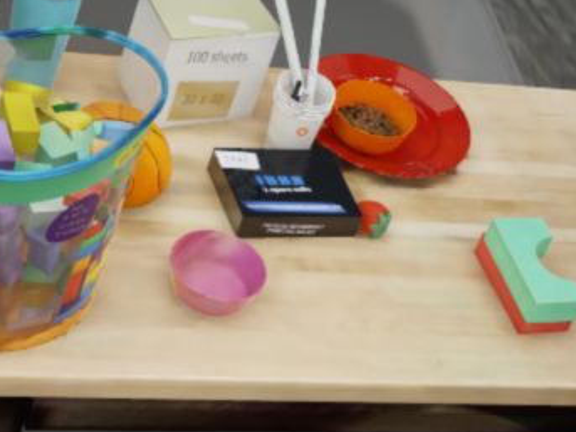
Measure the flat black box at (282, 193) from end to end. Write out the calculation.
Actual size: about 17.7 cm
Endpoints: (217, 193), (350, 193)
Apparent size = 350 - 217 = 133 px
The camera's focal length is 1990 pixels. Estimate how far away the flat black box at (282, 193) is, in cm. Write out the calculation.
Distance from the camera = focal length * actual size / apparent size = 1990 * 17.7 / 133 = 264.8 cm
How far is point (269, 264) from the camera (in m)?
2.51
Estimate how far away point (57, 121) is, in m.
2.31
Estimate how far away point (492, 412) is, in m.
2.54
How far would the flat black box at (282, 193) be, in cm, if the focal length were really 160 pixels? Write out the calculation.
Distance from the camera = focal length * actual size / apparent size = 160 * 17.7 / 133 = 21.3 cm
